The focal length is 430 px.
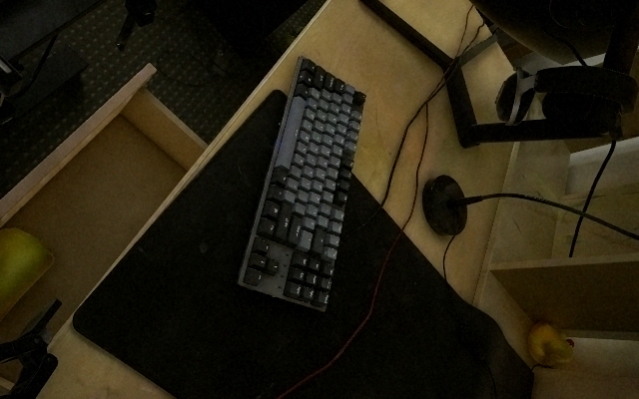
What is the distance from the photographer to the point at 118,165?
616mm

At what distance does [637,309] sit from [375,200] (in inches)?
20.45

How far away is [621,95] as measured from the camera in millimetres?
671

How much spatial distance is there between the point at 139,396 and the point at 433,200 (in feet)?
1.854

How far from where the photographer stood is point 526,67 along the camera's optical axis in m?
1.834

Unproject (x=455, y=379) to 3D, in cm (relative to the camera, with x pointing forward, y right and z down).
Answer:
(73.7, 23.6, 31.2)

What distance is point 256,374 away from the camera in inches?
20.37

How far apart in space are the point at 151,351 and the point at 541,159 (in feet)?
3.528

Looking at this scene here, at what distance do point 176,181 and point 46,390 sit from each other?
346 millimetres

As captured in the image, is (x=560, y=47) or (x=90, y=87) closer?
(x=560, y=47)

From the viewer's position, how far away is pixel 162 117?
1.940 feet

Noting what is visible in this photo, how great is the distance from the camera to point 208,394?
47.6 cm

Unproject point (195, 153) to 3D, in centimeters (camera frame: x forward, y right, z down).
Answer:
(62.8, -18.4, -6.9)

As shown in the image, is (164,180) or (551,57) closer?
(164,180)

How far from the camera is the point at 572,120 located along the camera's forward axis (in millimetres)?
757

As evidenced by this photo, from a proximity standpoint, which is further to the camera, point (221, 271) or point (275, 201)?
point (275, 201)

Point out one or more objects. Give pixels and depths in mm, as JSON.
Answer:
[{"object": "black gooseneck microphone", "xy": [439, 205], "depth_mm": 795}, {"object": "yellow rubber duck", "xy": [540, 347], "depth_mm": 885}]

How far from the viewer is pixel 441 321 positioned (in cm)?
76.3
